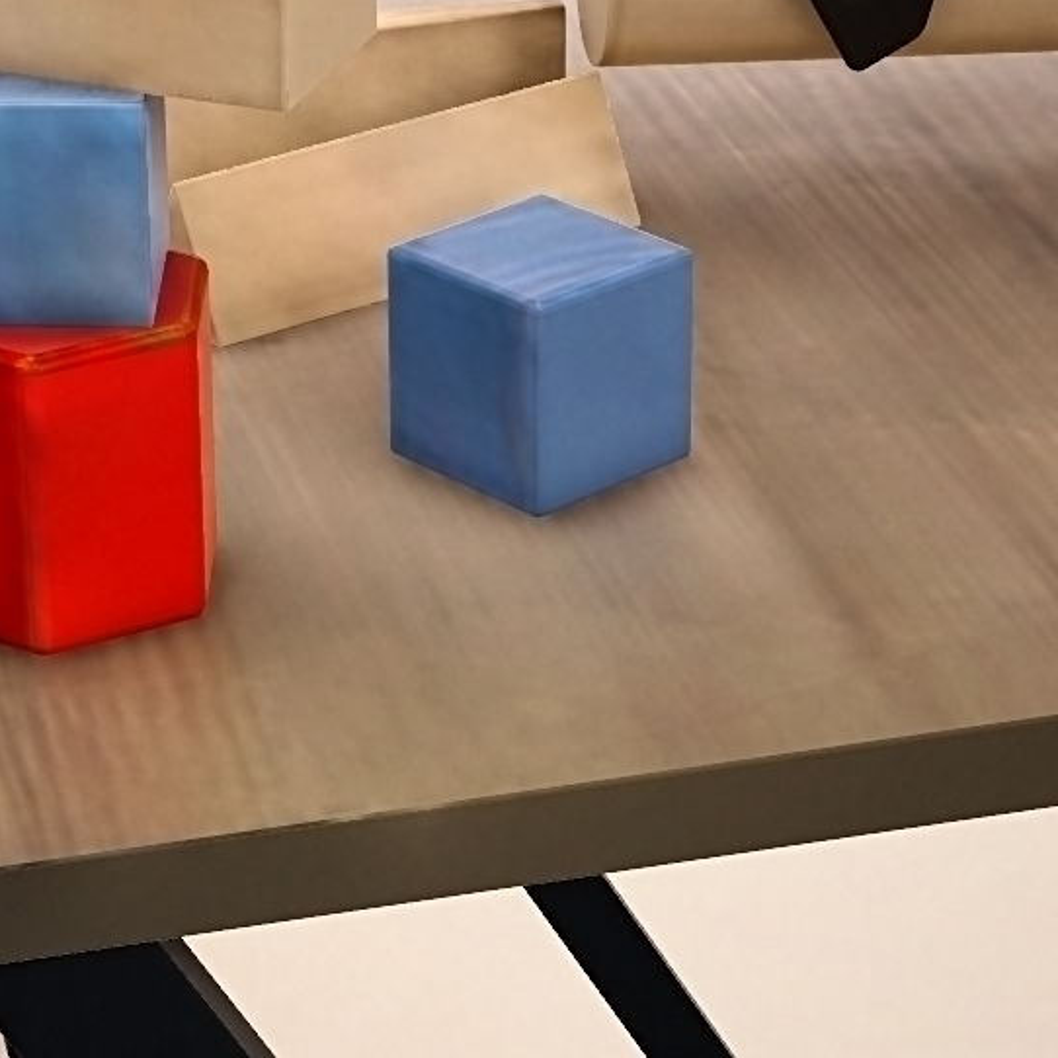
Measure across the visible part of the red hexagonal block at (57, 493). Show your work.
Physical size ≈ 4.0 cm
Edge pixels: (46, 328), (68, 649)
Size in pixels = √((68 - 46)² + (649 - 328)²) = 322 px
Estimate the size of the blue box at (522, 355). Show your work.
Physical size ≈ 4.0 cm
Edge pixels: (388, 355), (692, 355)
Size in pixels = 692 - 388 = 304 px
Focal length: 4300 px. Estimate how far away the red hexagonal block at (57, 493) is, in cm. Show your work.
Depth = focal length · physical size / size in pixels = 4300 · 4.0 / 322 = 53.4 cm
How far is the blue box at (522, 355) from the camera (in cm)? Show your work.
Depth = focal length · physical size / size in pixels = 4300 · 4.0 / 304 = 56.6 cm
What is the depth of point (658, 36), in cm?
63.6
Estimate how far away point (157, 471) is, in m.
0.52
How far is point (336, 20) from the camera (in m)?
0.51
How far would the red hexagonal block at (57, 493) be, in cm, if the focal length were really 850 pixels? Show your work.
Depth = focal length · physical size / size in pixels = 850 · 4.0 / 322 = 10.6 cm
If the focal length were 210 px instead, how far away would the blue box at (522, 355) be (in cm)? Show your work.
Depth = focal length · physical size / size in pixels = 210 · 4.0 / 304 = 2.8 cm
